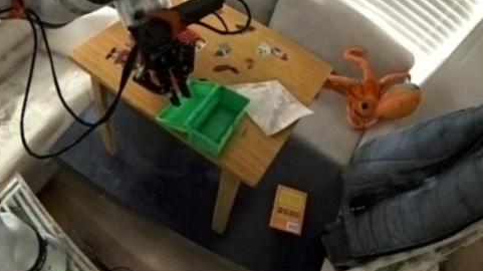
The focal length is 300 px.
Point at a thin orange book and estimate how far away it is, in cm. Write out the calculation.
Position in the image: (288, 219)
Endpoints: (274, 206), (304, 213)
Apparent size = √((304 − 274)² + (213 − 206)²) = 31 px
Real size ≈ 13.0 cm
Distance from the camera = focal length × real size ÷ apparent size = 300 × 13.0 ÷ 31 = 125.8 cm
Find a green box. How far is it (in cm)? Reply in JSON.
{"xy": [200, 116], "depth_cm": 59.5}
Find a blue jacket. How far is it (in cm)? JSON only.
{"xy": [474, 166], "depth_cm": 55.3}
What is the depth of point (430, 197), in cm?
64.5
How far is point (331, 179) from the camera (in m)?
1.359
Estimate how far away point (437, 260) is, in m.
0.760
